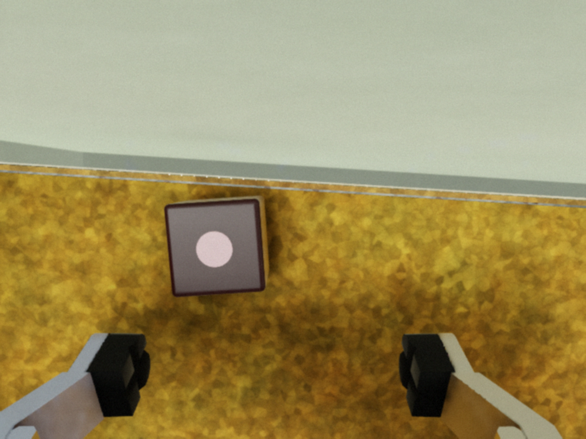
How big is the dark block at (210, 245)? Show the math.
Actual size ≈ 3.8 cm
Opposite edges: (168, 249), (266, 242)
Apparent size = sqrt((266 - 168)^2 + (249 - 242)^2) = 98 px
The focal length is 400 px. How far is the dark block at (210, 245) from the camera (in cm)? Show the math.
Depth = focal length * actual size / apparent size = 400 * 3.8 / 98 = 15.5 cm
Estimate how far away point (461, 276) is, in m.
0.190
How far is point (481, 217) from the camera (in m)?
0.187
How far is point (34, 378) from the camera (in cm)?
19.1
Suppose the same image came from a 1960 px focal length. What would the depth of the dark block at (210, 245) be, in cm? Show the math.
Depth = focal length * actual size / apparent size = 1960 * 3.8 / 98 = 76.0 cm
